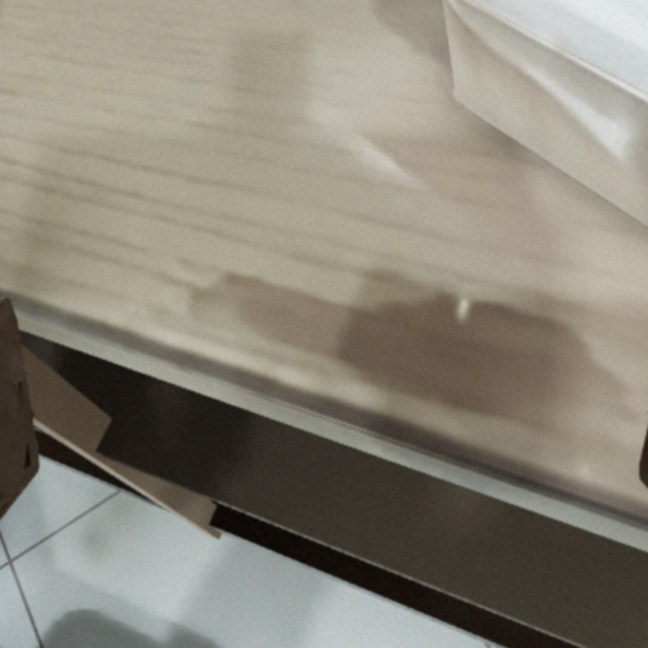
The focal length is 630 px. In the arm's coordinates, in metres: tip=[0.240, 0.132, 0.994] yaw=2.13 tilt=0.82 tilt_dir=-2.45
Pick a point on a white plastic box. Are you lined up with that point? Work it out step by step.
White plastic box: pixel (565, 129)
Going straight down, the gripper lands at: (401, 640)
Error right in the image ≈ 0.057 m
Error up in the image ≈ 0.104 m
Image right, in the arm's axes = (cos(yaw), sin(yaw)) = (cos(2.13), sin(2.13)) = (-0.531, 0.848)
Image up, in the arm's axes = (-sin(yaw), cos(yaw)) = (-0.848, -0.531)
Move = error right · image right + error up · image up = 0.057 · (-0.531, 0.848) + 0.104 · (-0.848, -0.531) = (-0.118, -0.007) m
Target = tip + move = (0.240, 0.132) + (-0.118, -0.007) = (0.122, 0.125) m
Distance to move = √((-0.118)² + (-0.007)²) = 0.118 m
Lined up (within 0.02 m)? 0.118 ≥ 0.02, so no
